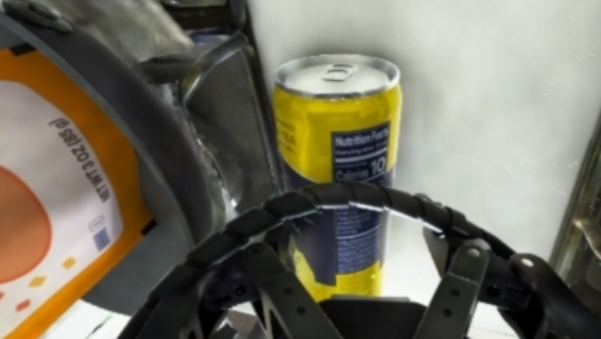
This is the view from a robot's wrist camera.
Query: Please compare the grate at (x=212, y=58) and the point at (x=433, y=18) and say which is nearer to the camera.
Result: the point at (x=433, y=18)
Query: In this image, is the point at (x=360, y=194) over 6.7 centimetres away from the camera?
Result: yep
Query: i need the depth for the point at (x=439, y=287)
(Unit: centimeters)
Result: 10.3 centimetres
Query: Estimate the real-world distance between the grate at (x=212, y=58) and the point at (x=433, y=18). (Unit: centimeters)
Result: 10.5 centimetres
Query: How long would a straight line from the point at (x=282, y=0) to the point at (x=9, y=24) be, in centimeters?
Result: 10.4 centimetres
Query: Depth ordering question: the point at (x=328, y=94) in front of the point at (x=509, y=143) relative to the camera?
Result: yep
